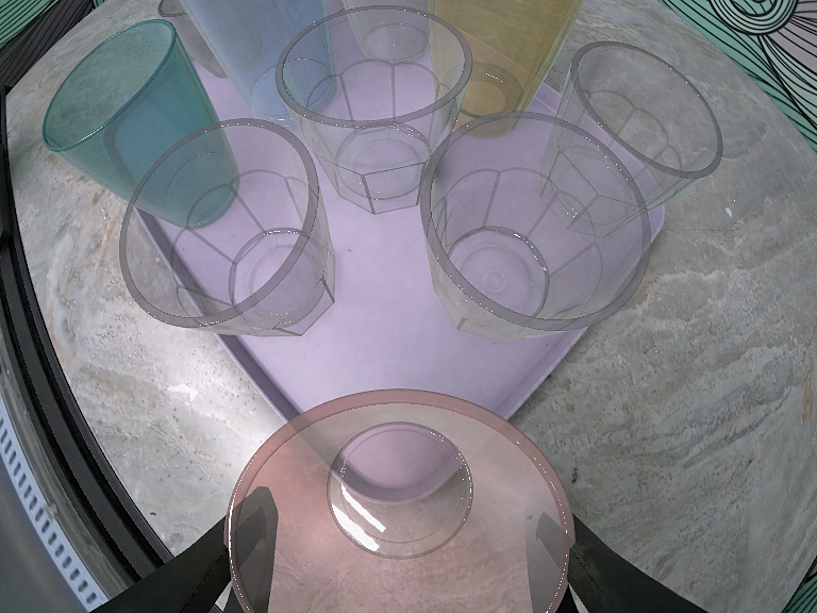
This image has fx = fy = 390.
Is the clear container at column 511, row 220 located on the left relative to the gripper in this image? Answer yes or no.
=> no
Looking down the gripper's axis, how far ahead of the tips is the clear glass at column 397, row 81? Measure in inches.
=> About 6.2in.
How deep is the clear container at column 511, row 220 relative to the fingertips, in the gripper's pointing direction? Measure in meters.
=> The clear container at column 511, row 220 is 0.132m ahead.
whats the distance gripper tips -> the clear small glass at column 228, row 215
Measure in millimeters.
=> It measures 157mm.
